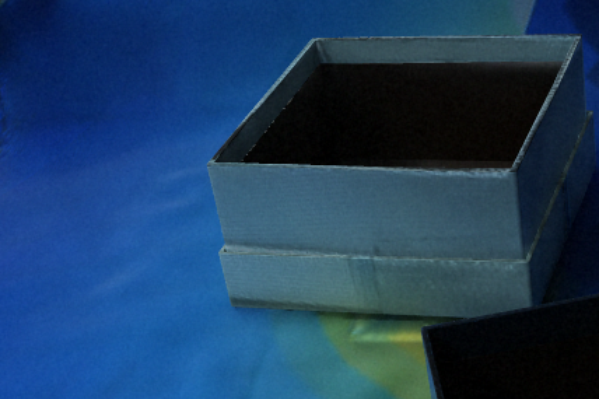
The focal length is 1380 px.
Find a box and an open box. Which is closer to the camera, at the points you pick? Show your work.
Box: pixel (322, 287), depth ≈ 64.8 cm
Open box: pixel (377, 143), depth ≈ 76.7 cm
Comparison: 64.8 < 76.7
Answer: box
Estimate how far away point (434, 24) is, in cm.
86.4
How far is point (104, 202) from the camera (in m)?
0.804
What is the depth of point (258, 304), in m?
0.669
